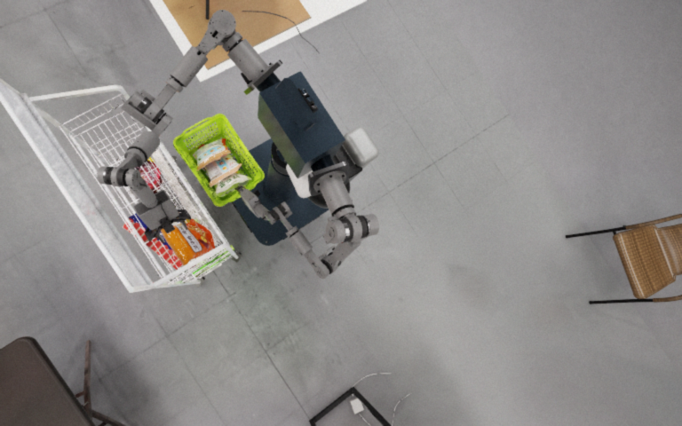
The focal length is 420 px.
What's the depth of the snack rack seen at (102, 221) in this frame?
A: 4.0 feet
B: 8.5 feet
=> A
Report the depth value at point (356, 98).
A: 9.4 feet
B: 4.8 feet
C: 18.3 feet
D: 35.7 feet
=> A
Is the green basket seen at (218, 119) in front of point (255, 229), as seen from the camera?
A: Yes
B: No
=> A
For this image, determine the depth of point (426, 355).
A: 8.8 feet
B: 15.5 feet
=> A
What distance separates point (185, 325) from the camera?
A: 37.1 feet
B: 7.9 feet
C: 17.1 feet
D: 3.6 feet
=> B
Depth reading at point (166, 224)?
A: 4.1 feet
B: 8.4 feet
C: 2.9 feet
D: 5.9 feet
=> A
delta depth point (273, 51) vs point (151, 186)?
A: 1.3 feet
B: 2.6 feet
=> B
